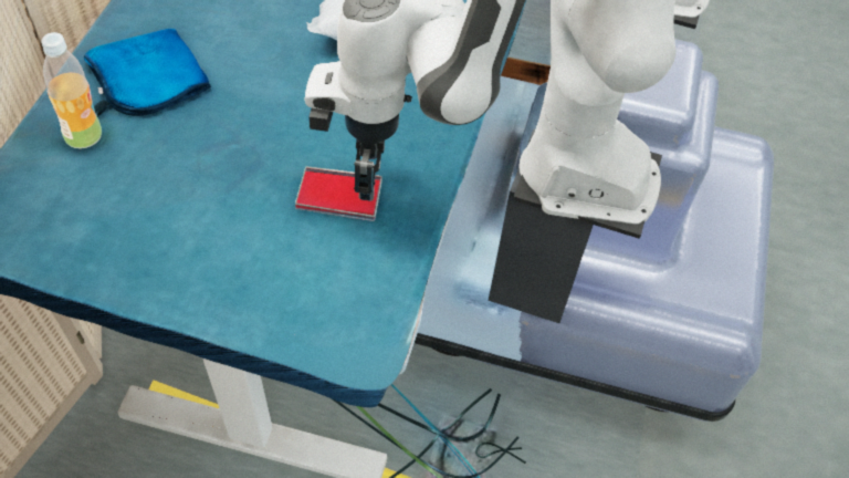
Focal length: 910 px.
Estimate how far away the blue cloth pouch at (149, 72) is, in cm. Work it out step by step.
True span ≈ 16.0 cm
Edge pixels: (100, 85), (196, 61)
Span in pixels = √((196 - 100)² + (85 - 61)²) = 99 px
Depth = focal length × true span / span in pixels = 910 × 16.0 / 99 = 147.1 cm
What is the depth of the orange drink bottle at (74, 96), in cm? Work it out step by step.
True span ≈ 5.8 cm
Edge pixels: (52, 104), (90, 91)
Span in pixels = √((90 - 52)² + (104 - 91)²) = 40 px
Depth = focal length × true span / span in pixels = 910 × 5.8 / 40 = 131.9 cm
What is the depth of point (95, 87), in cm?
151.5
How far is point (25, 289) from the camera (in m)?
1.311
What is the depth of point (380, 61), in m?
1.117
